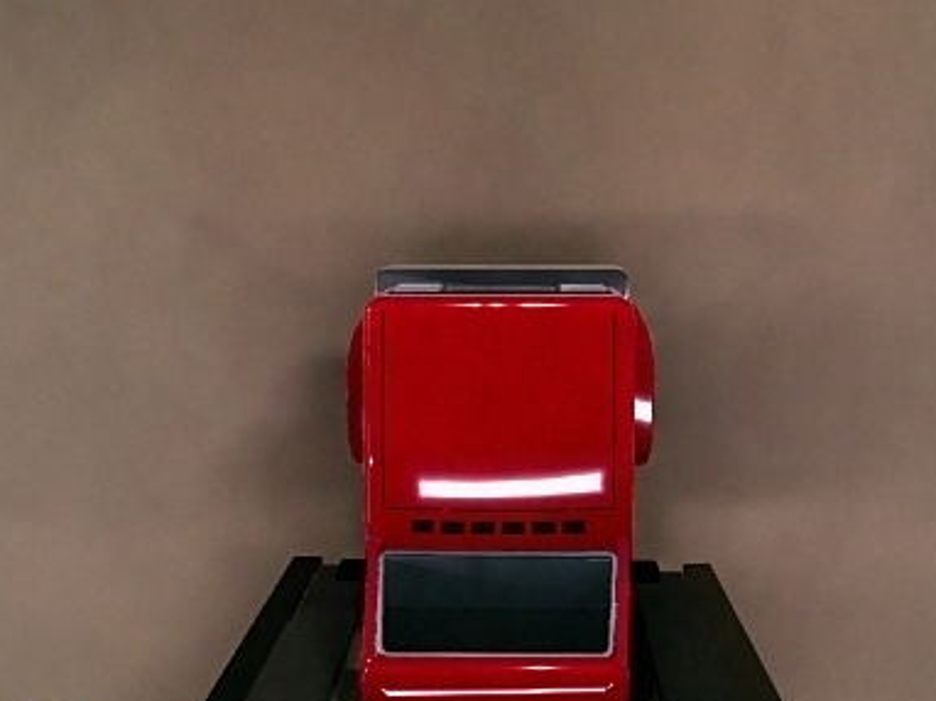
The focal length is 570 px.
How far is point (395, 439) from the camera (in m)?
0.08
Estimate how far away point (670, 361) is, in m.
0.12
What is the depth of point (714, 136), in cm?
11.0
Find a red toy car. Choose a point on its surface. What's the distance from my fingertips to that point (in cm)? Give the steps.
Where the fingertips would meet: pixel (503, 599), depth ≈ 10.3 cm
Red toy car: pixel (461, 533), depth ≈ 8.0 cm
Forward = object depth − fingertip depth = 8.0 − 10.3 = -2.3 cm
Right of the fingertips ≈ -0.5 cm
Down from the fingertips ≈ -2.2 cm
Distance = √(forward² + right² + down²) = √((-2.3)² + (-0.5)² + (-2.2)²) = 3.2 cm
